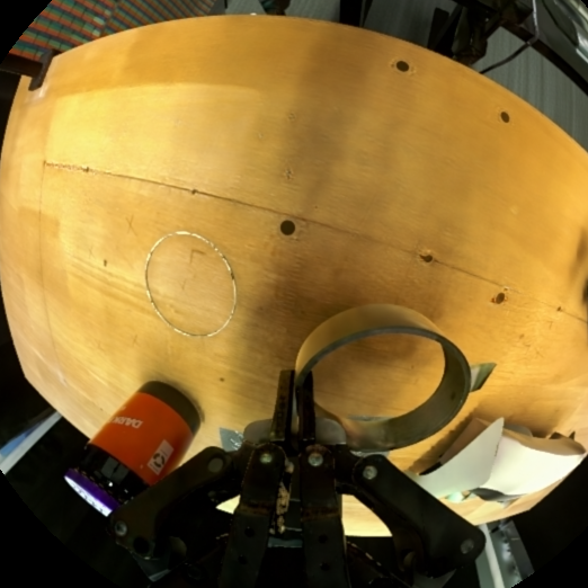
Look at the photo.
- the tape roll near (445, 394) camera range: 4.5 in
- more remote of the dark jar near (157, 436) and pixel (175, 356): pixel (175, 356)
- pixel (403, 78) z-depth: 4.3 in
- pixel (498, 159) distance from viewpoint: 4.5 in
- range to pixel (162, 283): 7.1 in
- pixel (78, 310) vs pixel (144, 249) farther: pixel (78, 310)
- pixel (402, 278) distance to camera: 6.0 in
